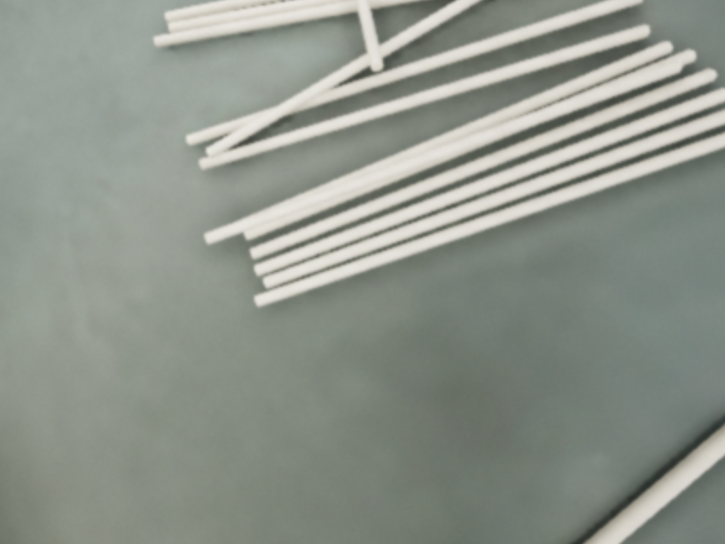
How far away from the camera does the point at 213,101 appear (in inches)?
4.72

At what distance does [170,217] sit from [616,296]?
4.95 inches

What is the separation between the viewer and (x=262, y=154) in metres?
0.12

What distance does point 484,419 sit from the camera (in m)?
0.11

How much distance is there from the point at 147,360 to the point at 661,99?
159mm

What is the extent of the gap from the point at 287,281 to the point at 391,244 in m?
0.03

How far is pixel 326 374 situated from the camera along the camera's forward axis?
0.377 ft

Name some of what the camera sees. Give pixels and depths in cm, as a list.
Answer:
- white stick [623,523]: 10.9 cm

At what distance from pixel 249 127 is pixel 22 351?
103 millimetres

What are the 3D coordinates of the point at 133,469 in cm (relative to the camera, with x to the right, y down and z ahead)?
(-6.8, 5.7, 11.4)

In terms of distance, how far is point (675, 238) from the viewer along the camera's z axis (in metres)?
0.12

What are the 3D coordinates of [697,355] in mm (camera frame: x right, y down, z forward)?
(77, 18, 114)

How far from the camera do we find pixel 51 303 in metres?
0.12

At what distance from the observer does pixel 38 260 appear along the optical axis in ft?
0.39

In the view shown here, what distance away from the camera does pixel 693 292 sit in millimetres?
115
